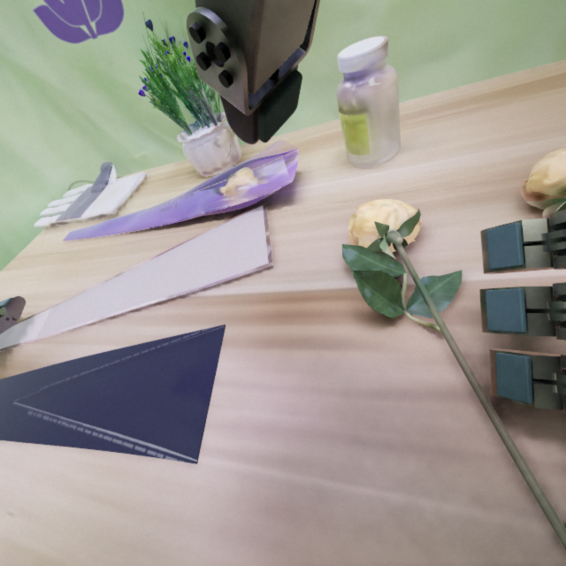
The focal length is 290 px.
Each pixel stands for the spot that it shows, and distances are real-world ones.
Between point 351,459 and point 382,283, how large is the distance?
0.116 meters

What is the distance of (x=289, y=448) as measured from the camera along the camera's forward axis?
18.7 centimetres

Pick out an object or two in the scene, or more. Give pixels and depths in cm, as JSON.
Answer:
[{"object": "translucent jar", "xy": [373, 139], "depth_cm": 32.9}, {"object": "yellow rose", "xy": [393, 217], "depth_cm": 24.8}, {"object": "purple bouquet sleeve", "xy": [194, 202], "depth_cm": 40.1}, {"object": "pale pink bouquet sleeve", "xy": [154, 279], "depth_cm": 35.1}, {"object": "navy bouquet sleeve", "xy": [57, 405], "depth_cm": 27.4}, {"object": "flower pot", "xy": [212, 136], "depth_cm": 45.5}]

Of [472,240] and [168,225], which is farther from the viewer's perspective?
[168,225]

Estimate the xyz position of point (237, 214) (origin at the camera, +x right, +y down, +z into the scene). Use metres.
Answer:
(-0.061, -0.092, 0.391)

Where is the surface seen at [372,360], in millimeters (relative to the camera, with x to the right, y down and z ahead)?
(63, 55, 206)

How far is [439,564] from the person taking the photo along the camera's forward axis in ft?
0.442

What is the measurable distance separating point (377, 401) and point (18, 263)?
653 millimetres

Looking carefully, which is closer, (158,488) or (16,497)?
(158,488)

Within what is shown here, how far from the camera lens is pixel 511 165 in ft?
0.925

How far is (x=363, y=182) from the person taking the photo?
34.4cm

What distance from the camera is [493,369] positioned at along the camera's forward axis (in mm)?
156

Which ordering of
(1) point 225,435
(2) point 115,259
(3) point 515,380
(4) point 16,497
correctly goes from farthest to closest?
(2) point 115,259
(4) point 16,497
(1) point 225,435
(3) point 515,380

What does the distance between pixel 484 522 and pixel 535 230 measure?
5.61 inches

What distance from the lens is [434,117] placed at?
0.385 metres

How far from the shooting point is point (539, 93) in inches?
13.46

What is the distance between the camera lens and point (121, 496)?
7.96 inches

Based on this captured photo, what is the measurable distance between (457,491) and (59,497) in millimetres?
270
